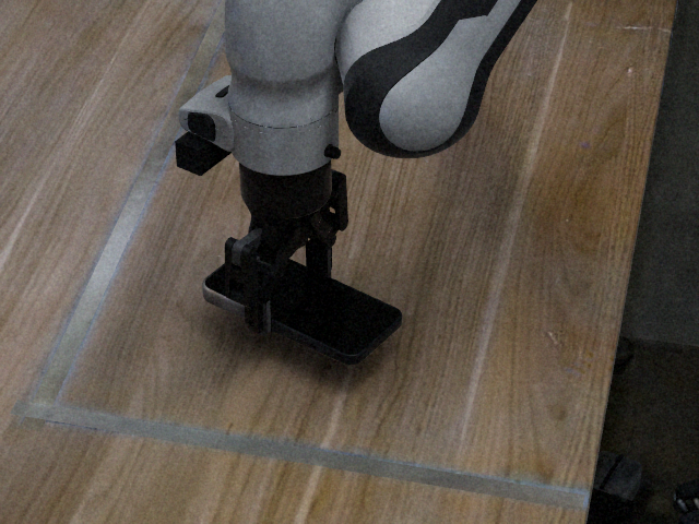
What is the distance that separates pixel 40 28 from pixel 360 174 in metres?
0.43

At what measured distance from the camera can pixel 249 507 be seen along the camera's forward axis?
1646 millimetres

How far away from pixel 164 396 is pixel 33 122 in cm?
44.3

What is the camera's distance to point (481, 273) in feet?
6.19

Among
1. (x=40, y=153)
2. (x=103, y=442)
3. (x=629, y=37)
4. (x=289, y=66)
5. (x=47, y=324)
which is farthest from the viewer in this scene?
(x=629, y=37)

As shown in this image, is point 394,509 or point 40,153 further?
point 40,153

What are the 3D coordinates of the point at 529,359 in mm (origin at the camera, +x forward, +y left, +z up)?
(1790, -155, -84)

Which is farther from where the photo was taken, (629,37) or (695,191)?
(695,191)

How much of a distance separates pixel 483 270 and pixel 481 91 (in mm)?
372

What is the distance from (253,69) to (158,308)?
1.079 feet

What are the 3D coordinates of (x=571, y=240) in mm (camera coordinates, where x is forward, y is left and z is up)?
(1926, -206, 20)

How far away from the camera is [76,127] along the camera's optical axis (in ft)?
6.79

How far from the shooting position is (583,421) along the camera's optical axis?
1.73 metres

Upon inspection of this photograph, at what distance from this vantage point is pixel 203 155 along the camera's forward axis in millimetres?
1686

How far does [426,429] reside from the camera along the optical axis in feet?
5.64

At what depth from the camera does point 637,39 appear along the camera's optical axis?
2.21m

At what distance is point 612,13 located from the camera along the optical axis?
7.380 ft
